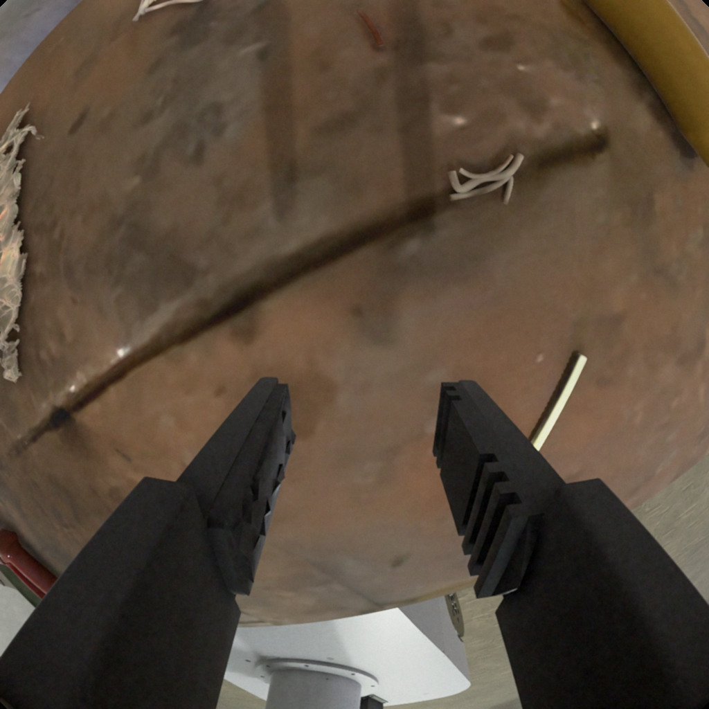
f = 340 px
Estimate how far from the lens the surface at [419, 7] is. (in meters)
It's 0.064 meters away.
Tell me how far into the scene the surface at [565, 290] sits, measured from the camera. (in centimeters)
Approximately 8.7 centimeters.
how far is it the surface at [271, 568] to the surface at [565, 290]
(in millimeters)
They're about 154 millimeters apart.
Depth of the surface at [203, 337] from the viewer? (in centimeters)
About 9.7 centimeters.
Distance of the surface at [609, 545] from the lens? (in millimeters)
19 millimeters.
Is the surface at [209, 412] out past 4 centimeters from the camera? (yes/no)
Yes
